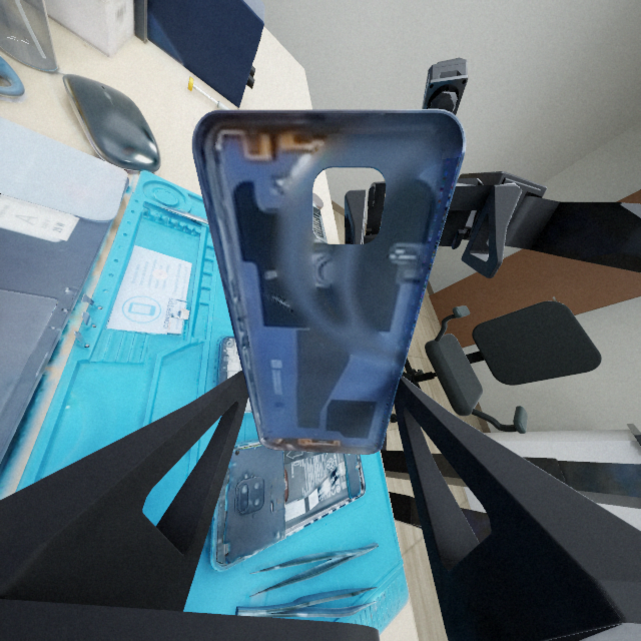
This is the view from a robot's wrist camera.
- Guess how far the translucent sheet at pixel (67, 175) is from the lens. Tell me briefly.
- The depth is 17.6 cm.
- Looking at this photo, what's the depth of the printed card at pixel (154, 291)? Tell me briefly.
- Its depth is about 19.1 cm.
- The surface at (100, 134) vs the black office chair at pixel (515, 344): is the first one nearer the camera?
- Yes.
